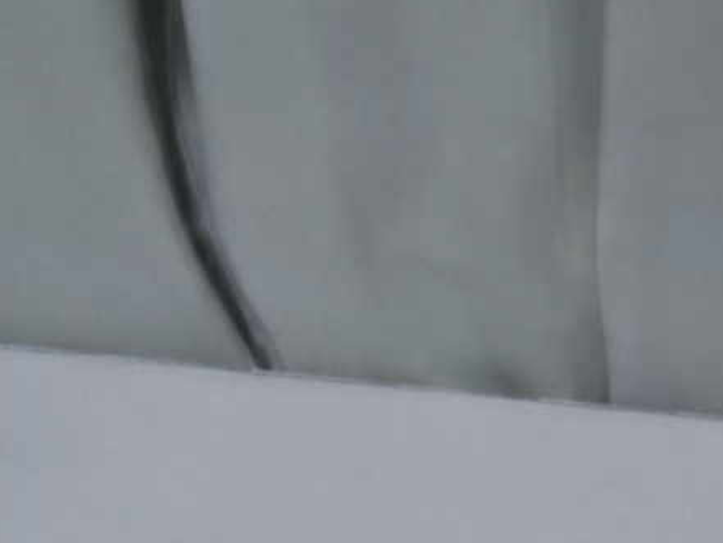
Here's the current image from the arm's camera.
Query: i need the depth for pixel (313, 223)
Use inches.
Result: 16.3 inches.
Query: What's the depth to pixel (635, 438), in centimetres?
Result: 40.4 centimetres.
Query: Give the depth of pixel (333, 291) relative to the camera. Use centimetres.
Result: 42.7 centimetres.
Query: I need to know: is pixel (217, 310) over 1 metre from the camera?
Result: No.
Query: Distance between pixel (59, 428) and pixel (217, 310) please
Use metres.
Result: 0.069 metres.
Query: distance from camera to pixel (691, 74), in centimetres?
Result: 35.1 centimetres.
